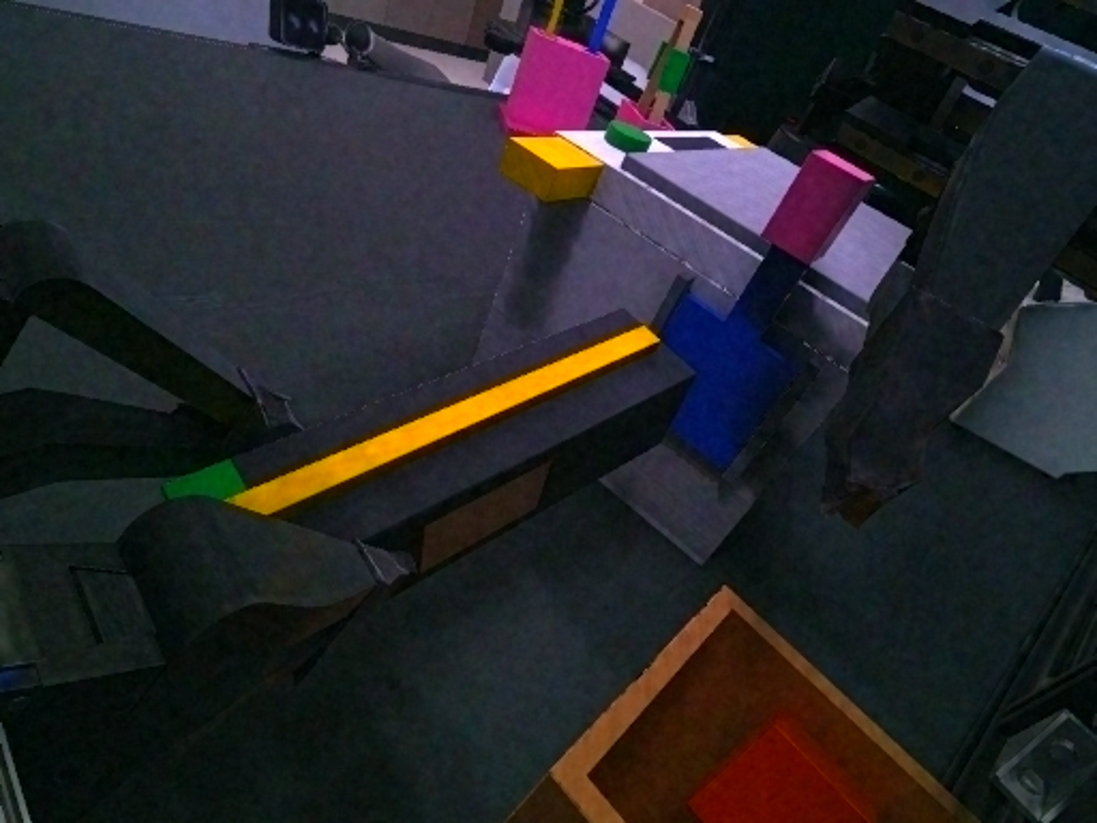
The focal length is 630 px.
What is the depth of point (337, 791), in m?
0.171
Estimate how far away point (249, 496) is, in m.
0.136
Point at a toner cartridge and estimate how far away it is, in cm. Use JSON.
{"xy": [395, 466], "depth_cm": 15.2}
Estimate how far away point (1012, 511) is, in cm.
43.1
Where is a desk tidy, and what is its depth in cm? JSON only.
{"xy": [568, 101], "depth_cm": 67.5}
